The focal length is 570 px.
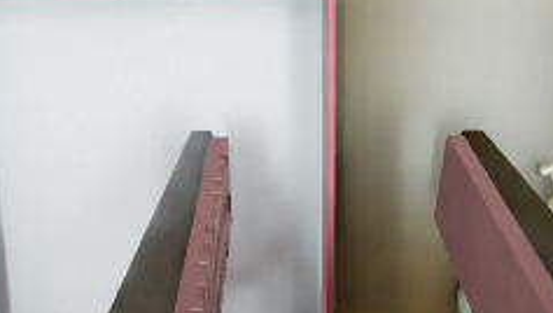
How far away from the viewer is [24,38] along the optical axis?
12.7 cm

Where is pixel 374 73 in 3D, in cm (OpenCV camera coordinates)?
(2.3, -1.9, 13.1)

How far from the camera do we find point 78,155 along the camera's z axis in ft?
0.43

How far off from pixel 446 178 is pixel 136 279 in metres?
0.06

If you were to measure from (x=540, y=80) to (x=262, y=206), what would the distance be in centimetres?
7.1

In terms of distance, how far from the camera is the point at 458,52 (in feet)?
0.43

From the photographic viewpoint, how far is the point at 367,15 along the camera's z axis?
0.421ft

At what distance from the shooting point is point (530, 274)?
73 millimetres

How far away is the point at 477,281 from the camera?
90mm

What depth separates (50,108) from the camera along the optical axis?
5.13 inches

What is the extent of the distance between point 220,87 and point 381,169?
0.140ft

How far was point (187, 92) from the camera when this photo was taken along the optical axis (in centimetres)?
12.9

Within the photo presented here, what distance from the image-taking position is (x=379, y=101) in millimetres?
133

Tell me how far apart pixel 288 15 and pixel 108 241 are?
6.8 centimetres

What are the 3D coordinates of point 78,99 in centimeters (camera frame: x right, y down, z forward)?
(-4.5, -1.3, 13.0)

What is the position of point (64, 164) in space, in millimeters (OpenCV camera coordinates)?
(-49, 2, 133)
